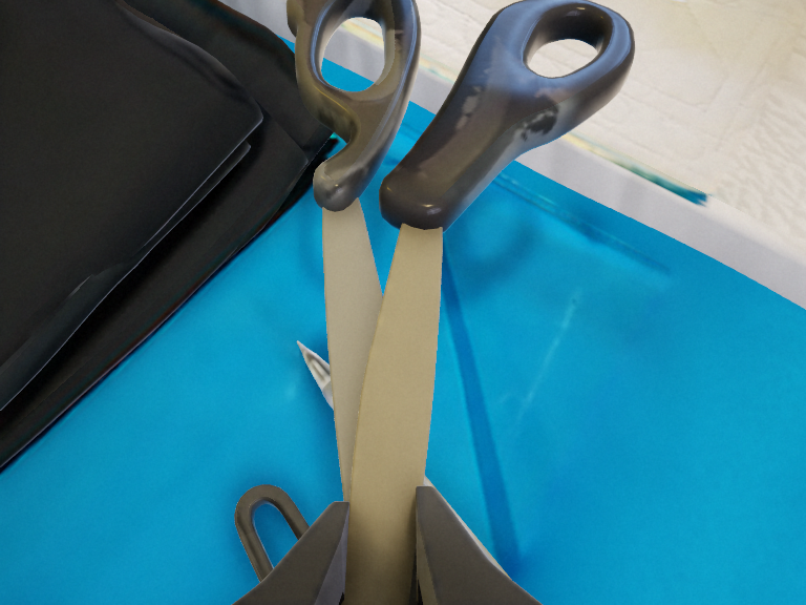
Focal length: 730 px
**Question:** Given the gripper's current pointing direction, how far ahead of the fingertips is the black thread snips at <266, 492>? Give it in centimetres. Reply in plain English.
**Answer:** For the fingertips to be even with the black thread snips at <266, 492>, the arm must advance 8.8 centimetres.

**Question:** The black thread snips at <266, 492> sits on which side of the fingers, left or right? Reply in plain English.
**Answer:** The side of the gripper that the black thread snips at <266, 492> is on is the left.

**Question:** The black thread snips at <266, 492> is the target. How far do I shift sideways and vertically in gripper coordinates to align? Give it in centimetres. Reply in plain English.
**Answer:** The sideways and vertical offset from the gripper's axis to the black thread snips at <266, 492> is 3.9 centimetres left and 6.0 centimetres down.

